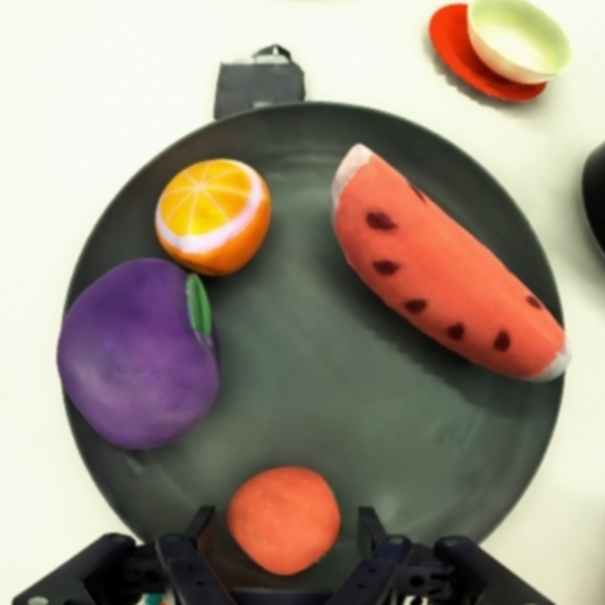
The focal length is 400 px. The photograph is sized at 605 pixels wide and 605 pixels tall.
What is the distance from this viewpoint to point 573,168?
22.8 centimetres

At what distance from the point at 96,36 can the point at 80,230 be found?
0.163 meters

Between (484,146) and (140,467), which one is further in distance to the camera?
(484,146)

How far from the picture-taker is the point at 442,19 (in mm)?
229

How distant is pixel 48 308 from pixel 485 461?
0.855 ft

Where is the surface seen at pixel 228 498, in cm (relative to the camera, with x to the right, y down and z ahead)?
(-3.8, 10.1, 18.5)

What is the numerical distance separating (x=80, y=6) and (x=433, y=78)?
291 millimetres

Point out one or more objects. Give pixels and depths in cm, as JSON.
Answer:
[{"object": "red watermelon slice", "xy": [507, 341], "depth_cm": 15.4}, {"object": "orange plush fruit", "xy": [236, 217], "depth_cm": 16.3}, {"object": "purple plush fruit", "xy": [119, 338], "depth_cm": 13.0}]

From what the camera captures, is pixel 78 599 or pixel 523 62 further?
pixel 523 62

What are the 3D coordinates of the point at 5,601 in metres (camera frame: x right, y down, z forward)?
(-0.212, 0.214, 0.170)

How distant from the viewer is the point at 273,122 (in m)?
0.189

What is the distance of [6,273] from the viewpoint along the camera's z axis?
0.662ft

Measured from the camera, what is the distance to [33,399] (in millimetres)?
193

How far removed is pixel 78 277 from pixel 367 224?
0.135m

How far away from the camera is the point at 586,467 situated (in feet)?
0.660

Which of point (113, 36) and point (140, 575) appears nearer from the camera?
point (140, 575)

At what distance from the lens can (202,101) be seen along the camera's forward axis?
221mm

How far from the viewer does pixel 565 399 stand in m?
0.206
